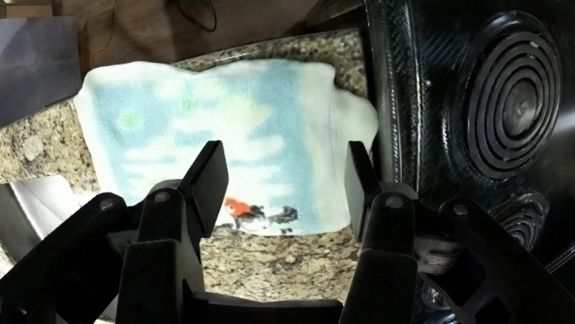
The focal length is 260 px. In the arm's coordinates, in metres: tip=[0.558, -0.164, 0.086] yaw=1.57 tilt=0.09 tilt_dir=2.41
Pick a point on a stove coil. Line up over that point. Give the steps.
Stove coil: pixel (518, 103)
Going straight down, the gripper lands at: (284, 98)
Error right in the picture ≈ 0.220 m
Error up in the picture ≈ 0.009 m
Picture right, in the arm's axes = (cos(yaw), sin(yaw)) = (cos(1.57), sin(1.57)) = (0.001, 1.000)
Picture up, in the arm's axes = (-sin(yaw), cos(yaw)) = (-1.000, 0.001)
Move = error right * picture right + error up * picture up = 0.220 * (0.001, 1.000) + 0.009 * (-1.000, 0.001) = (-0.009, 0.220) m
Target = tip + move = (0.558, -0.164) + (-0.009, 0.220) = (0.549, 0.056) m
Length of the move = sqrt((-0.009)^2 + 0.220^2) = 0.220 m
Lined up to begin with (within 0.02 m)? 0.220 >= 0.02, so no
